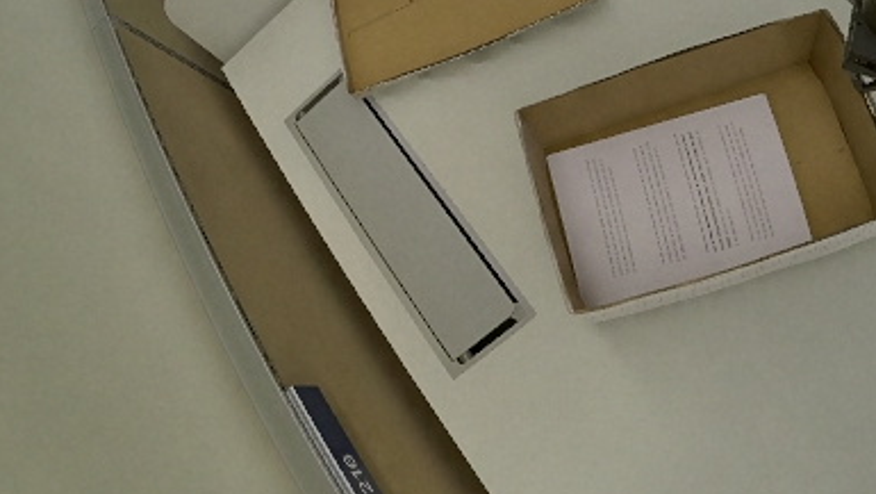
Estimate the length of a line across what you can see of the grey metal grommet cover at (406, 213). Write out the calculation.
True span ≈ 10.4 cm
Edges: (373, 238), (432, 195)
Span in the image = √((432 − 373)² + (238 − 195)²) = 73 px
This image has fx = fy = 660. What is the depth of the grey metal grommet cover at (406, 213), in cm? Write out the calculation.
Distance = focal length × true span ÷ span in the image = 660 × 10.4 ÷ 73 = 94.0 cm
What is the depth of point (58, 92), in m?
0.732
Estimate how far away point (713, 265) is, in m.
0.758
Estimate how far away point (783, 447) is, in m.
0.692
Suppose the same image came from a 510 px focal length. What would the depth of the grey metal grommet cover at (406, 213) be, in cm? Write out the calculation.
Distance = focal length × true span ÷ span in the image = 510 × 10.4 ÷ 73 = 72.7 cm
